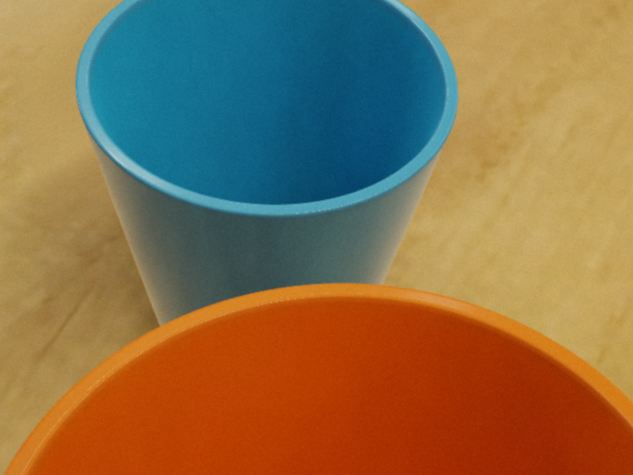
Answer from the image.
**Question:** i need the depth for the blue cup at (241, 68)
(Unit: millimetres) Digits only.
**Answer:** 238

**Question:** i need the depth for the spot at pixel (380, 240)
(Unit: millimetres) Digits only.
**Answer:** 196

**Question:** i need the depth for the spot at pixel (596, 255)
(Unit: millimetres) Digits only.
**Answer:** 282

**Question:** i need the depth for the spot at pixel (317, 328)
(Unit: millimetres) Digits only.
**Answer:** 130

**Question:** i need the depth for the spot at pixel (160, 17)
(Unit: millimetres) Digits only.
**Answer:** 217

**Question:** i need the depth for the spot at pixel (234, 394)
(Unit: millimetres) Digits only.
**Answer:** 132

